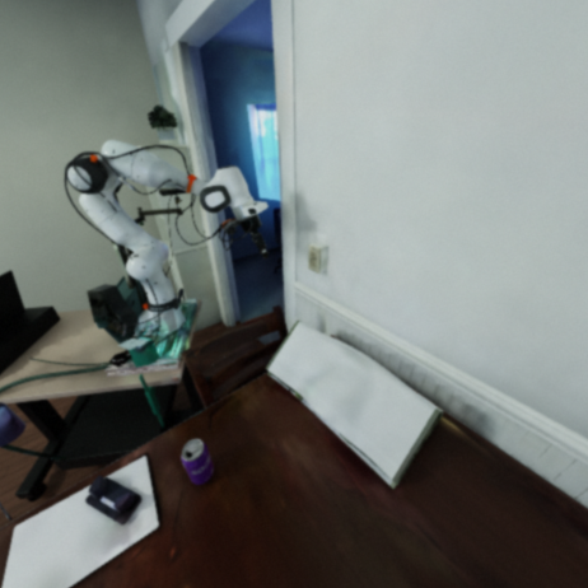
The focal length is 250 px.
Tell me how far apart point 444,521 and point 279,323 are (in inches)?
29.42

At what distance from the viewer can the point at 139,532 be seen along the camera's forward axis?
1.840ft

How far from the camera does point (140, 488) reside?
2.093ft

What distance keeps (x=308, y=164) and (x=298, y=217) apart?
219mm

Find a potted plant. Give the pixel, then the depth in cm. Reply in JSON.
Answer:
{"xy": [162, 116], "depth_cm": 164.3}

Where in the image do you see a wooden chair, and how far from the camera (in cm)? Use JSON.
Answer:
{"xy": [261, 323], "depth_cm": 101.9}

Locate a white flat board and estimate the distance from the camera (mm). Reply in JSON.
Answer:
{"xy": [70, 531], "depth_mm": 559}

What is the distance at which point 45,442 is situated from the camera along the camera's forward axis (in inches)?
57.95

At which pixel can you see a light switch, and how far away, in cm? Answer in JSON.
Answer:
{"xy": [316, 264], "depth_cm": 106.4}

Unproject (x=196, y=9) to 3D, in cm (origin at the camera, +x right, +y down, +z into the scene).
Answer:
(-47.2, -135.4, 118.4)

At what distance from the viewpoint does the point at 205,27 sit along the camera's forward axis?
4.241ft

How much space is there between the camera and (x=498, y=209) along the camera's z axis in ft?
1.941

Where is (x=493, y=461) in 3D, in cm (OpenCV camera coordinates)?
(55.8, 47.5, 71.9)

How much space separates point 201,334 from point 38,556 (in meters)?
1.909

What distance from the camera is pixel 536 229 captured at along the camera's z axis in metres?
0.555

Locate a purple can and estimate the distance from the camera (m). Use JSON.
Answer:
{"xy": [199, 466], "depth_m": 0.605}

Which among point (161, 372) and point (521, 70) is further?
point (161, 372)

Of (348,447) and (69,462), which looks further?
(69,462)

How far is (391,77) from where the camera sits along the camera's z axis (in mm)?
668

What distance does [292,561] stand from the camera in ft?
1.749

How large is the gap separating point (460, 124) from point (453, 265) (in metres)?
0.334

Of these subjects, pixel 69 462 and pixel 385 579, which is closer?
pixel 385 579
